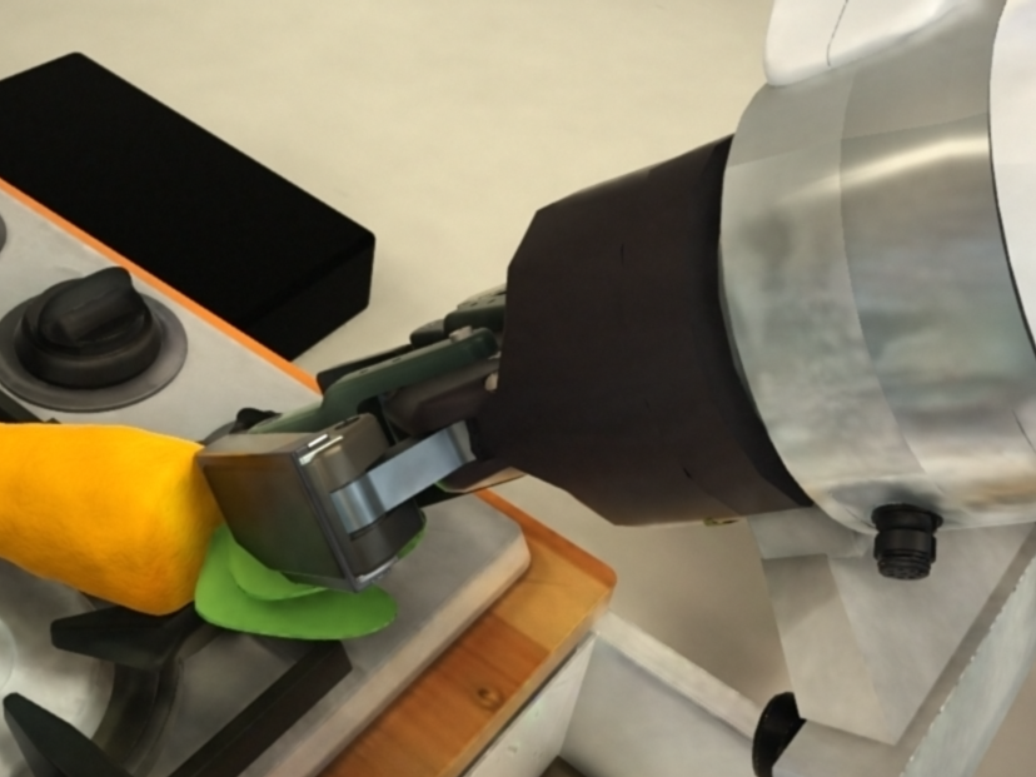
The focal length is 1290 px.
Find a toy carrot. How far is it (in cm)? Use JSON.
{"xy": [45, 492], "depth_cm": 28.9}
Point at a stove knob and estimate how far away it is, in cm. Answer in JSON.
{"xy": [109, 332], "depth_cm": 38.6}
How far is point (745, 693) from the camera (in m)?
1.059
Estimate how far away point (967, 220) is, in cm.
18.1
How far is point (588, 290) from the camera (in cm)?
23.8
